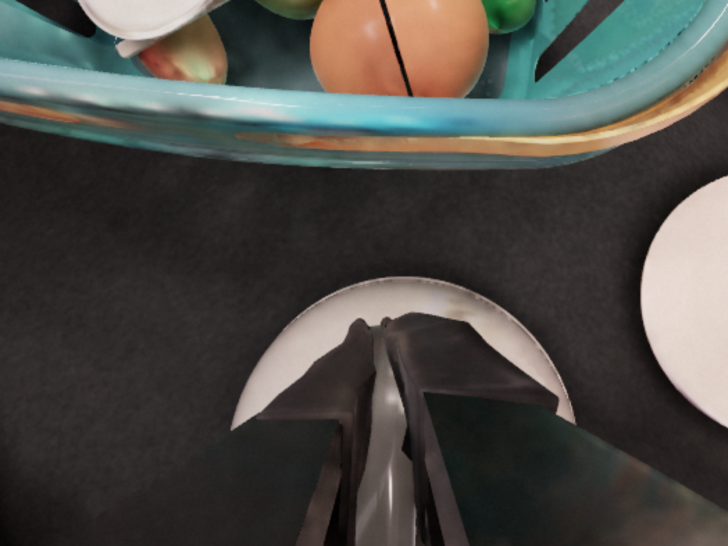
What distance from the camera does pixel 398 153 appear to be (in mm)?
131

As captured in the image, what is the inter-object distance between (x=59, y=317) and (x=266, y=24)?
14.9 cm

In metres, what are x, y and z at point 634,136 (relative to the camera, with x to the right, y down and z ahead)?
(0.053, -0.027, 0.113)

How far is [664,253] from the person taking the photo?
218 millimetres

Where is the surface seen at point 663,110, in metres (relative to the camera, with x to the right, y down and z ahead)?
(0.056, -0.031, 0.108)

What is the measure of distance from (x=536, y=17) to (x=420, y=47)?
0.073 meters

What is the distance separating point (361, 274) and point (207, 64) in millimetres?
99

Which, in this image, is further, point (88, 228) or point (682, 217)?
point (88, 228)

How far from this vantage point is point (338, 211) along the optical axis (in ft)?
0.800

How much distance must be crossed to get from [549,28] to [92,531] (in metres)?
0.218

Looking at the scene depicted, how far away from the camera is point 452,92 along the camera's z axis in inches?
7.89

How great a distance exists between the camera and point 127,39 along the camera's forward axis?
22.0 cm

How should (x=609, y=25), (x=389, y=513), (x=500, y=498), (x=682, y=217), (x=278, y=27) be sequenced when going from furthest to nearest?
(x=278, y=27)
(x=682, y=217)
(x=609, y=25)
(x=389, y=513)
(x=500, y=498)

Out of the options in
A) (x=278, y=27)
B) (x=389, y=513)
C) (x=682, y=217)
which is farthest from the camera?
(x=278, y=27)

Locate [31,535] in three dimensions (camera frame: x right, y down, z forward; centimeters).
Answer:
(-13.0, 10.2, 25.4)

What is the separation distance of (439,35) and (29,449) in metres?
0.226

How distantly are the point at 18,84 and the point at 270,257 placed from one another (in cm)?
13.2

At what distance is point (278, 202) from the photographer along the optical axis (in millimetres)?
247

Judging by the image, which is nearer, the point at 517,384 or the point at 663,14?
the point at 517,384

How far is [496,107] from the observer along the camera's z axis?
109 millimetres

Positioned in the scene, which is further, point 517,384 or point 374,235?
point 374,235

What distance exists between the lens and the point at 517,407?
0.189ft

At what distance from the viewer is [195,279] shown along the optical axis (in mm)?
251
